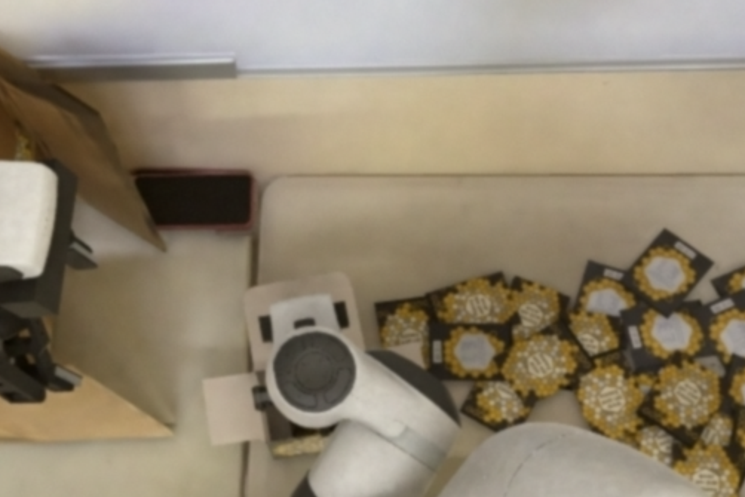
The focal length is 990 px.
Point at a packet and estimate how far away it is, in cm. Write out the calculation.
Position in the image: (616, 404)
Endpoints: (581, 409), (637, 383)
Apparent size = sqrt((637 - 581)**2 + (409 - 383)**2) = 62 px
Real size ~ 7.5 cm
Distance from the camera = focal length * real size / apparent size = 990 * 7.5 / 62 = 119.8 cm
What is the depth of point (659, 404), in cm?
119.1
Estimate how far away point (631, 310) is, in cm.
124.6
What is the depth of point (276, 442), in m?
1.14
